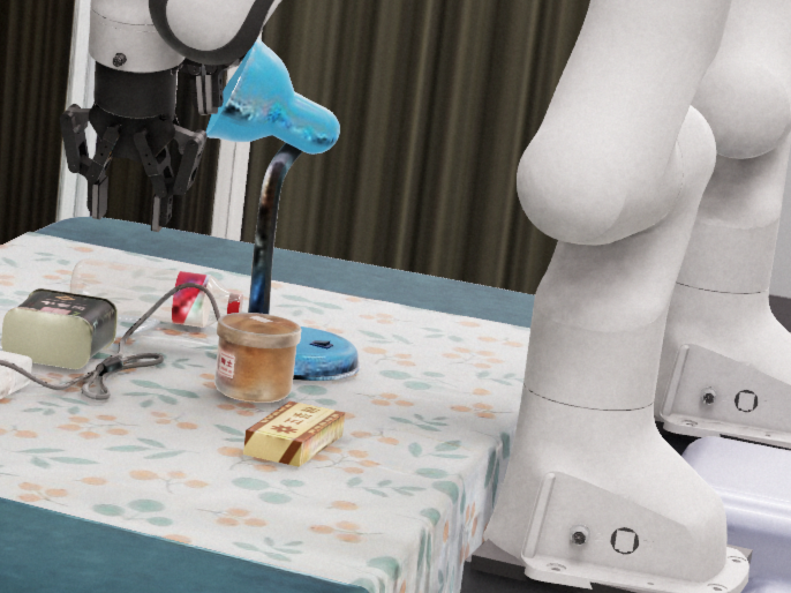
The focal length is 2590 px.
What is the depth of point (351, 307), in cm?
294.7
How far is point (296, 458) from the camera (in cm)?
235.3
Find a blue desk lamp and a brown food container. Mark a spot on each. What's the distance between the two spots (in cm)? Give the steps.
Blue desk lamp: pixel (260, 90), depth ≈ 261.9 cm
Brown food container: pixel (246, 380), depth ≈ 252.4 cm
Gap across the image ≈ 28.9 cm
Depth gap = 261.9 - 252.4 = 9.5 cm
Distance = √(gap across the image² + depth gap²) = √(28.9² + 9.5²) = 30.4 cm
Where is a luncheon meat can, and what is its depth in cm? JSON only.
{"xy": [50, 342], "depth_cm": 257.9}
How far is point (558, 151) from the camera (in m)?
2.024
